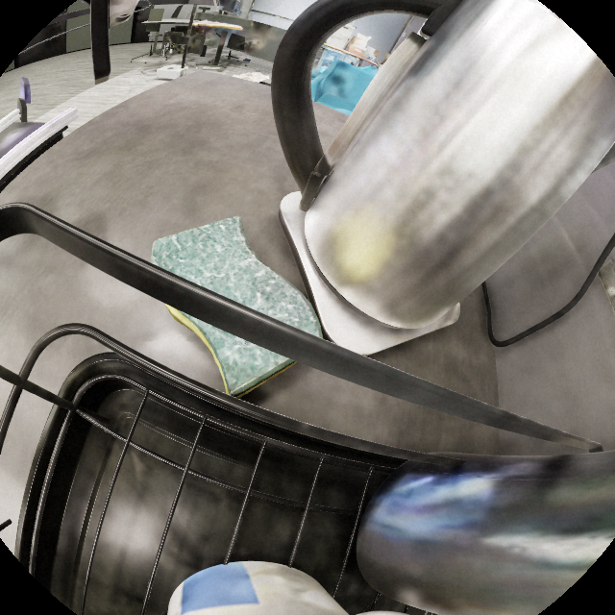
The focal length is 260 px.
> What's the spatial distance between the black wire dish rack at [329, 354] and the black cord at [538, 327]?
26.5 cm
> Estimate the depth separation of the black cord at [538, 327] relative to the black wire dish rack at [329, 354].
14.6 cm
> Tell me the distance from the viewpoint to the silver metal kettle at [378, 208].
13.4 cm
